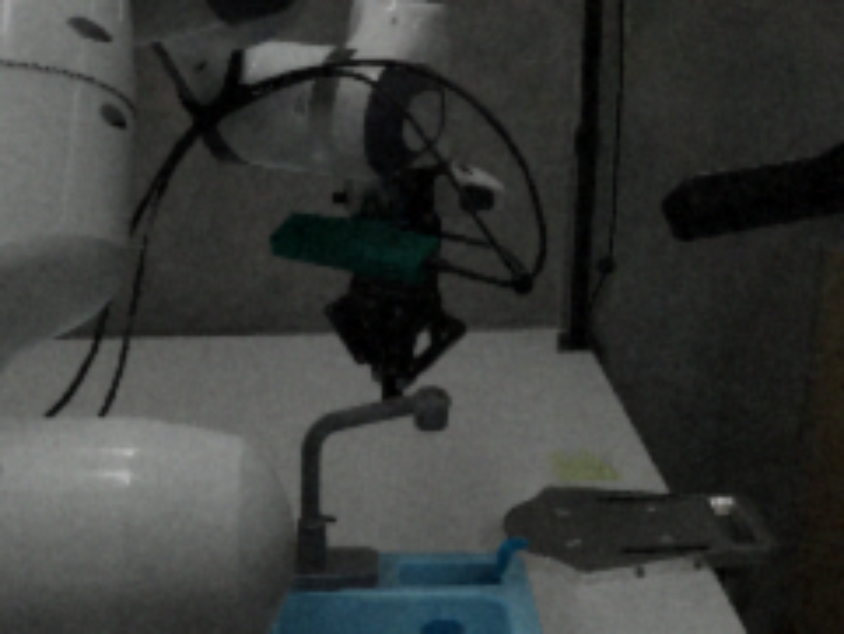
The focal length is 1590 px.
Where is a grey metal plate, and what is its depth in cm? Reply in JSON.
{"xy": [607, 551], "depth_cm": 162.7}
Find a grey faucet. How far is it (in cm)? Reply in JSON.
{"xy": [348, 562], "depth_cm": 140.7}
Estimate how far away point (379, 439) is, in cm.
191.5
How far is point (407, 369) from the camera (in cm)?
132.6
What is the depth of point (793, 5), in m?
2.27
